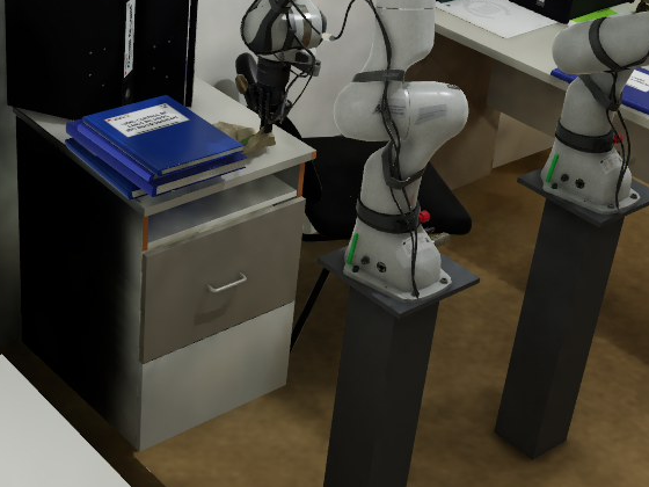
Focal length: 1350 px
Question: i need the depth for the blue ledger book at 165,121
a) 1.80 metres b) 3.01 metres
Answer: b)

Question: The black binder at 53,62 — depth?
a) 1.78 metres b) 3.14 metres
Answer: b)

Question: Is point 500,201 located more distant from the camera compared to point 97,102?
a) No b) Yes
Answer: b)

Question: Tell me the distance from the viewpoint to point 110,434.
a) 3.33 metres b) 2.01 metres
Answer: a)

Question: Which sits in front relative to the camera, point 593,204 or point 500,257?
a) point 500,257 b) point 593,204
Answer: b)

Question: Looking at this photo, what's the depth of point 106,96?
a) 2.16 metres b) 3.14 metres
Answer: b)

